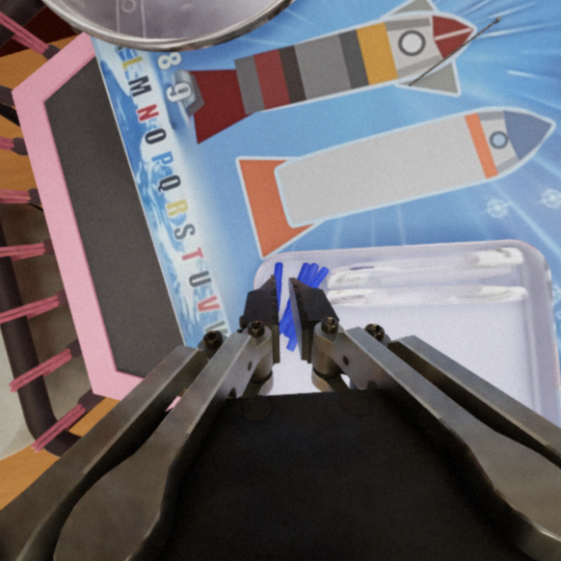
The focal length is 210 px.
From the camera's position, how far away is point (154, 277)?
37.8 cm

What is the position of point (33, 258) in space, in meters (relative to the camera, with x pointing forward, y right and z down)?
(0.439, -0.533, -0.048)

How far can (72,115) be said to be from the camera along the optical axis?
0.353m

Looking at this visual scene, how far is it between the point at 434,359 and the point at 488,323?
0.156 meters

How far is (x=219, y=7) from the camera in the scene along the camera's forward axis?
0.509 feet

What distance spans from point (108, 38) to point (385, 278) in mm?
263

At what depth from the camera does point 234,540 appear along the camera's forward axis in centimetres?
2.8

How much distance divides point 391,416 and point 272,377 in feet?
0.133

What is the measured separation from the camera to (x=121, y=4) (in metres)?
0.156

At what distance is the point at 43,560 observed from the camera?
0.025m

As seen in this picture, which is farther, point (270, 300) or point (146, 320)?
point (146, 320)

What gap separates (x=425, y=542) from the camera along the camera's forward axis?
0.028 meters

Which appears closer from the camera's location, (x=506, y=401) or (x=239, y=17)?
(x=506, y=401)

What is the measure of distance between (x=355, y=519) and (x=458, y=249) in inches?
6.74

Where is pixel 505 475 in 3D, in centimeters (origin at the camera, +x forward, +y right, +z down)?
(2.9, 2.9, 2.5)

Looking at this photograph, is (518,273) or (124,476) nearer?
(124,476)

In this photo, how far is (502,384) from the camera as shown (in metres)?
0.154
